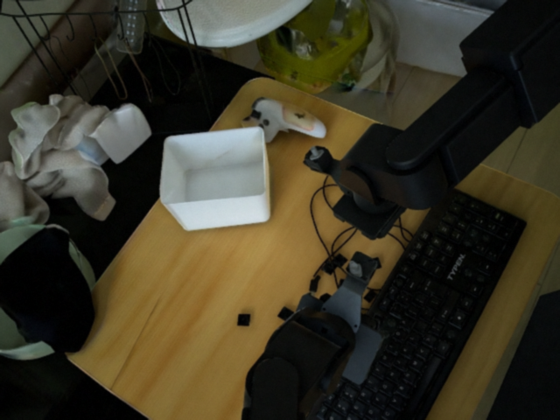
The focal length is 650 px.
Seen from the camera, the beige cloth at 40,146 lies at a depth of 106.1 cm.
When the black wire rack at 181,113 and the point at 390,56 are compared by distance to the camera, the closer is the black wire rack at 181,113.
The distance between the camera and the black cable at 315,281 comes out to 95.0 cm.
